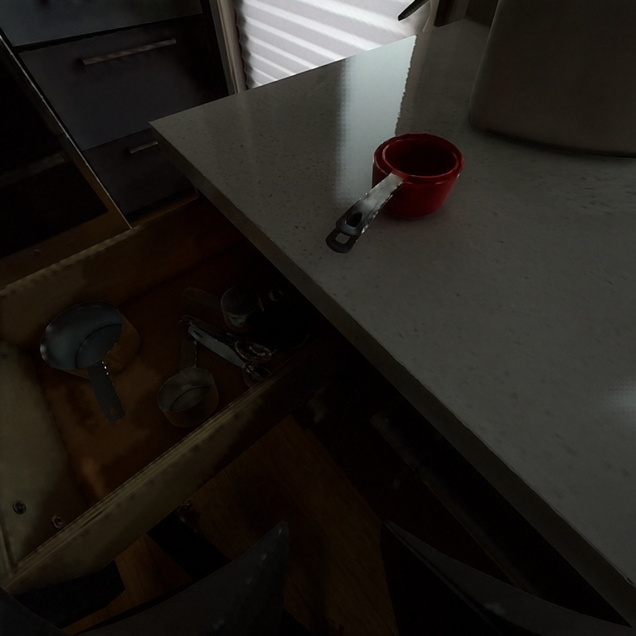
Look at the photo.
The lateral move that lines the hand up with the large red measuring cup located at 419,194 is 7.5 centimetres right.
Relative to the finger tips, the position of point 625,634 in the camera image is lower.
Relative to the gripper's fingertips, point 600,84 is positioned 24.8 centimetres right, 22.2 centimetres up and 24.1 centimetres forward.
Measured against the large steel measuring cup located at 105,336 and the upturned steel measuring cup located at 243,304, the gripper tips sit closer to the upturned steel measuring cup.
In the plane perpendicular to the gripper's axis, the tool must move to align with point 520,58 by 18.3 centimetres right and 25.0 centimetres up.
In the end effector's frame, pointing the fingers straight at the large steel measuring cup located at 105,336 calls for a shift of 27.4 centimetres left and 3.3 centimetres down.
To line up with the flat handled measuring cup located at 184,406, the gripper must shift left.
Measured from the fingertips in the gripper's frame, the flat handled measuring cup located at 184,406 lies 15.1 centimetres left, 8.6 centimetres down and 19.8 centimetres forward.
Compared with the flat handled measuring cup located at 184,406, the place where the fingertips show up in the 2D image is lower.
